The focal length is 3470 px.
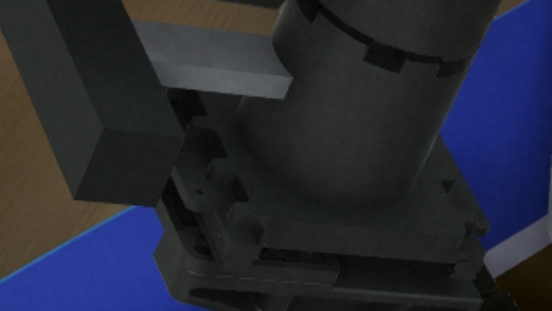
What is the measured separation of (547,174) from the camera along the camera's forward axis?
1.195 m

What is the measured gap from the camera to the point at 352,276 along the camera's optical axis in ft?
3.356

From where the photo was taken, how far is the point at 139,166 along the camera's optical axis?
948mm

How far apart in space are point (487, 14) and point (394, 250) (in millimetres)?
78

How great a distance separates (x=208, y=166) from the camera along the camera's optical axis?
1009mm

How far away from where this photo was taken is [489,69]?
46.42 inches

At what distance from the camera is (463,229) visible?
1021 millimetres

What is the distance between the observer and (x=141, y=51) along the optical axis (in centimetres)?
97.4

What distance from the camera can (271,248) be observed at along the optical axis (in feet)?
3.306

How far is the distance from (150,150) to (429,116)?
9.4 centimetres

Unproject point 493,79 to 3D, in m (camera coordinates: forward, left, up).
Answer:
(1.180, -0.074, 0.026)

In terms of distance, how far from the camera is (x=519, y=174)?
3.912 feet

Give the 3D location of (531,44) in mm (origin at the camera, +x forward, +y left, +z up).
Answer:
(1179, -87, 38)

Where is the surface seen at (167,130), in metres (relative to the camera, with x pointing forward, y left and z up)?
(0.946, 0.029, 0.007)
